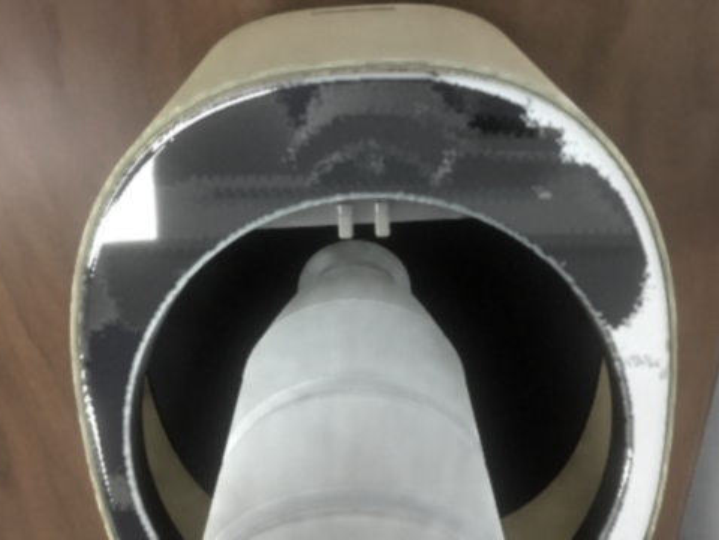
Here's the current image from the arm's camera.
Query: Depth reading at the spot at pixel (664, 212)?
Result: 26.5 centimeters.
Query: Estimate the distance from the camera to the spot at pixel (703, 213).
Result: 26.5 centimeters.
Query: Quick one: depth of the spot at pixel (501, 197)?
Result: 11.8 centimeters.
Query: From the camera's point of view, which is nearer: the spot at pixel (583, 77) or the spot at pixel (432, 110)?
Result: The spot at pixel (432, 110).
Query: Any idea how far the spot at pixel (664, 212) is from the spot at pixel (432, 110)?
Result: 18.9 centimeters.
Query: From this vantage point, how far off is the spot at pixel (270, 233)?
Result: 26.6 centimeters.
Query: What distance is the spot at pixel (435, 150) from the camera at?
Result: 11.7 centimeters.
